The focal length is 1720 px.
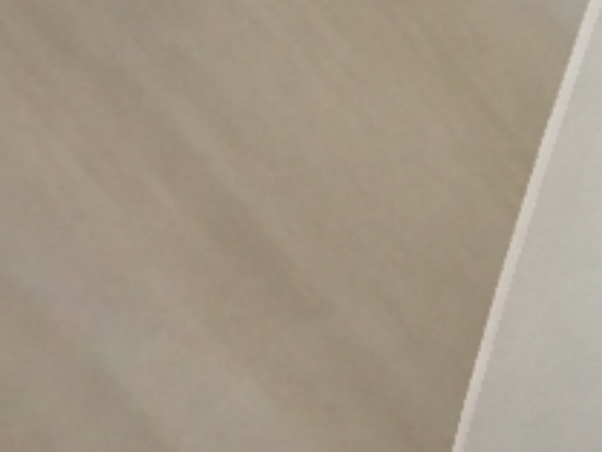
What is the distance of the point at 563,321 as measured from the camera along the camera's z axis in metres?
0.182

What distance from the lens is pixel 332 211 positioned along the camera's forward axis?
2.829 feet

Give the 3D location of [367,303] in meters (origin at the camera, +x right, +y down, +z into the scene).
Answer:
(0.033, 0.039, 0.861)

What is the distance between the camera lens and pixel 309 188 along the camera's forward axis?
85.9 centimetres

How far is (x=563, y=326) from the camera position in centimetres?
18.2

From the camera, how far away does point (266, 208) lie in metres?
0.846

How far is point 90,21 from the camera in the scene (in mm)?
822

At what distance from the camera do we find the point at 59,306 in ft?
2.589

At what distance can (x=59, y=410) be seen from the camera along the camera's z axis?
0.780 meters

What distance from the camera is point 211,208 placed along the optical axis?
0.832 m

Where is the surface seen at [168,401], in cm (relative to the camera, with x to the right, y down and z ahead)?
(-6.1, 8.2, 80.4)
